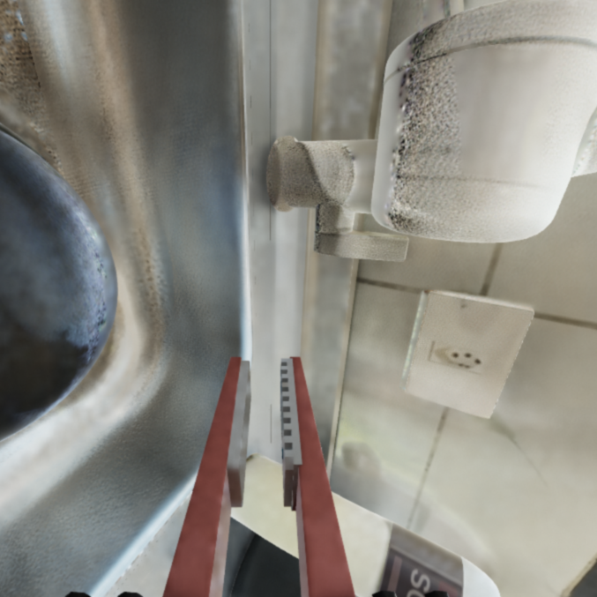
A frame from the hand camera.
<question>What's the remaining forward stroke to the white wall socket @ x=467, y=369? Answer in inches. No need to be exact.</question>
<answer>5 inches</answer>
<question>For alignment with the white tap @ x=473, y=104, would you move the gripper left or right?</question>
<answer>Right</answer>
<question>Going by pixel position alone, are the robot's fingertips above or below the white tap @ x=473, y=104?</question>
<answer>Below</answer>
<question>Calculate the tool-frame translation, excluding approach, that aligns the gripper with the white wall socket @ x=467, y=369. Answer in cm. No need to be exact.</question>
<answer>18 centimetres right, then 11 centimetres down</answer>
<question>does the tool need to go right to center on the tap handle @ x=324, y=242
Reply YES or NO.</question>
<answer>YES</answer>
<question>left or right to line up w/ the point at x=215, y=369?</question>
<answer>Left</answer>
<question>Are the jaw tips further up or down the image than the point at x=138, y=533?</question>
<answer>Up</answer>
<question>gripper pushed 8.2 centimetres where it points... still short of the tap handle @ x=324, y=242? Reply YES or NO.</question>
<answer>YES</answer>
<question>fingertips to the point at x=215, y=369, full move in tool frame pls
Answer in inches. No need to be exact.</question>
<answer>2 inches left, then 4 inches down, then 5 inches forward</answer>
